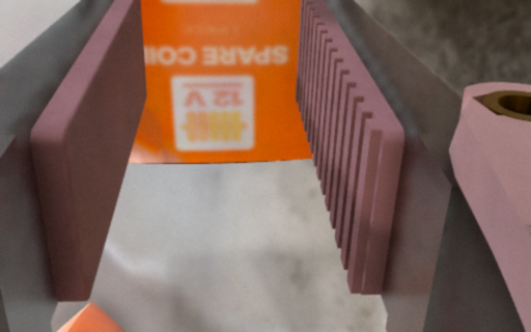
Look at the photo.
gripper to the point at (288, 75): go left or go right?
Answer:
right
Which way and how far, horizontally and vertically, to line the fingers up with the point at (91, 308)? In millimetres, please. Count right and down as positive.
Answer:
-48, 109
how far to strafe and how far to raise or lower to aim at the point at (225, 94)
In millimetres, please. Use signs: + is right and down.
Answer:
0, 21
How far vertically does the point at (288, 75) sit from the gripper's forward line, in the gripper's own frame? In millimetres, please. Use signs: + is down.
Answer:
17
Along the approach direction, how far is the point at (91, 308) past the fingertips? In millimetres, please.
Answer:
59
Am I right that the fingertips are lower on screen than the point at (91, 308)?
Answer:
no
